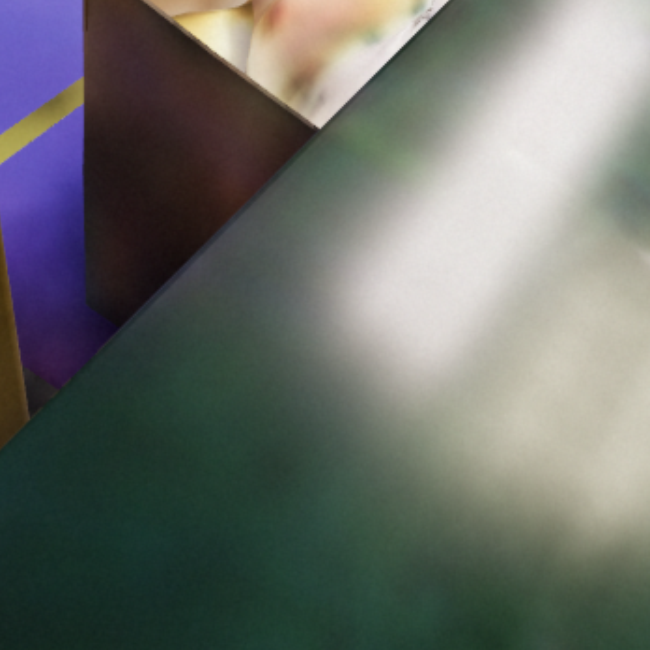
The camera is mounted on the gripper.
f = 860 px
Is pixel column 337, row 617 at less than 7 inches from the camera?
no
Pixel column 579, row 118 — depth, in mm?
558
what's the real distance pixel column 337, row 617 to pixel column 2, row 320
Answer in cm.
31.3
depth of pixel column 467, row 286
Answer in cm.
46.5
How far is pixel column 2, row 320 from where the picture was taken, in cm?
55.9
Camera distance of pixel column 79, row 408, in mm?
383
